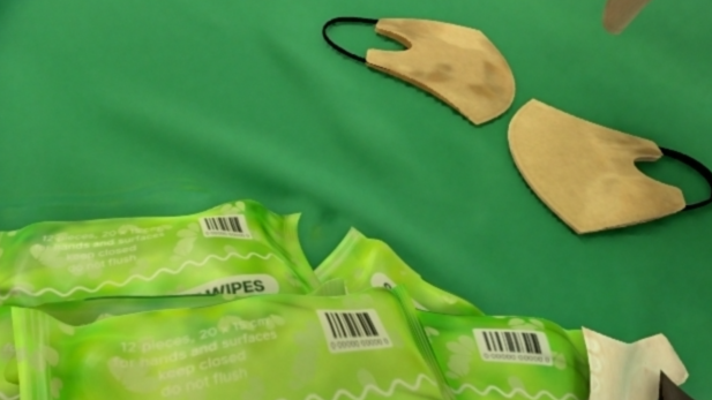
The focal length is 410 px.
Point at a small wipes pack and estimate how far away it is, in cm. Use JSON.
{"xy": [13, 262], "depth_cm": 15.8}
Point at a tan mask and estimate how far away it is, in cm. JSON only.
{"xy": [454, 77], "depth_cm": 30.4}
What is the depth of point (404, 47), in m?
0.326
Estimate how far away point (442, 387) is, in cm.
14.9
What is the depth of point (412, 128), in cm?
28.1
